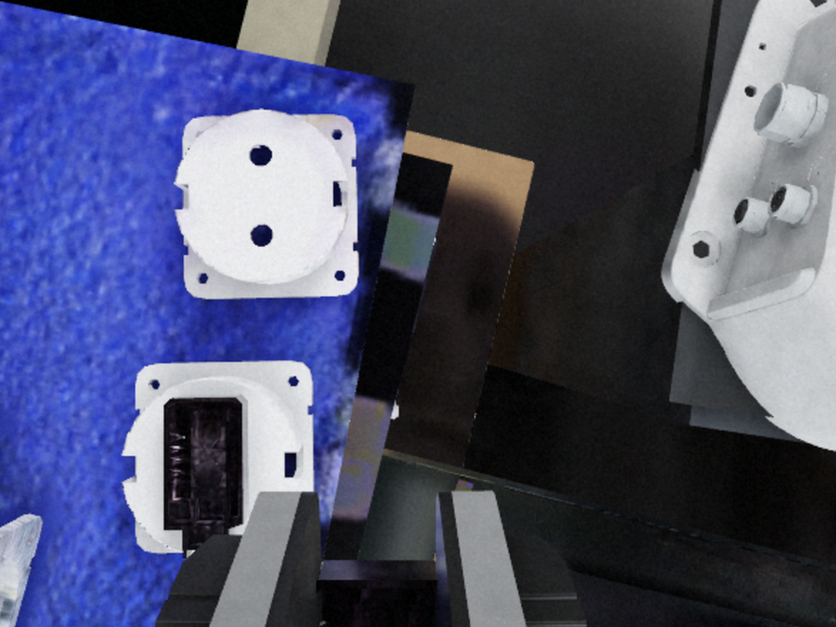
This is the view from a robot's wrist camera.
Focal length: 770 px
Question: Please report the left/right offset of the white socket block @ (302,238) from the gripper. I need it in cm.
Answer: 2.1 centimetres left

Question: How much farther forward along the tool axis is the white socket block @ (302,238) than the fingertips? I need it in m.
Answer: 0.102 metres

